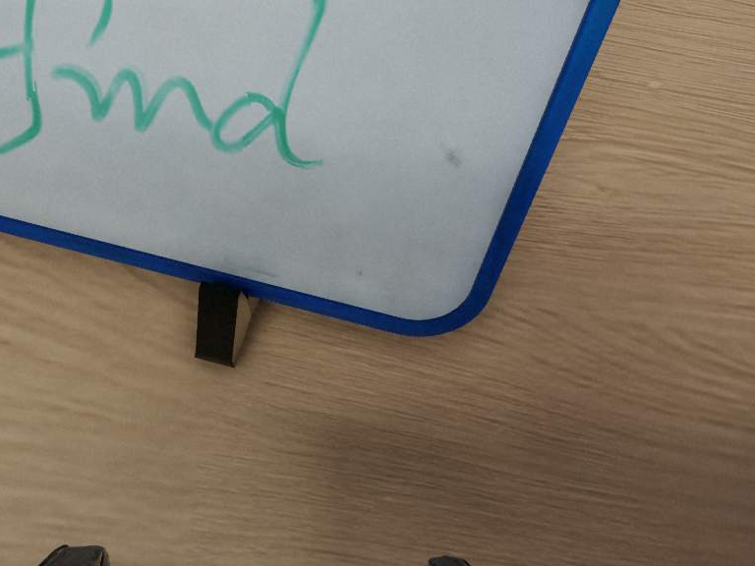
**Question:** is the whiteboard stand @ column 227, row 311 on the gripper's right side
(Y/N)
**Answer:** N.

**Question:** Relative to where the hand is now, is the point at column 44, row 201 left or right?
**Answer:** Left.

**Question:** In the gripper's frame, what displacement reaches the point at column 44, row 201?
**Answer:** Left 73 millimeters, then up 30 millimeters, then forward 112 millimeters.

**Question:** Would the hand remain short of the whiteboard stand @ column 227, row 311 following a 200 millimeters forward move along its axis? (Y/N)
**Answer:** N.

